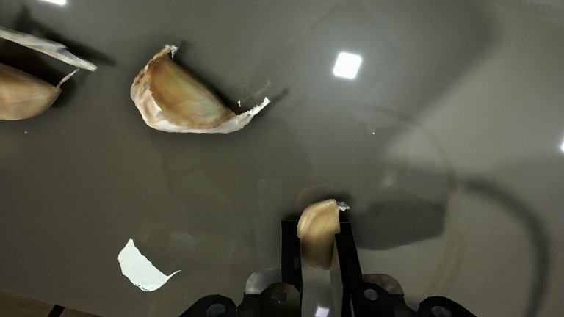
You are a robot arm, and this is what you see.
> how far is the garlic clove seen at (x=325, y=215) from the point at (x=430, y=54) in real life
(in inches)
Approximately 2.6in.
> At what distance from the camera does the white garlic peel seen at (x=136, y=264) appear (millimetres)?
The camera is 168mm from the white garlic peel seen at (x=136, y=264).
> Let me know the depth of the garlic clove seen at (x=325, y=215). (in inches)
About 5.9in from the camera.
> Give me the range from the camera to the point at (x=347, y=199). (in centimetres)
Around 15.9cm.
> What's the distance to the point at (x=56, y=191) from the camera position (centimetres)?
Depth: 15.8cm.
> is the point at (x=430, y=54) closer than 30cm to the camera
yes
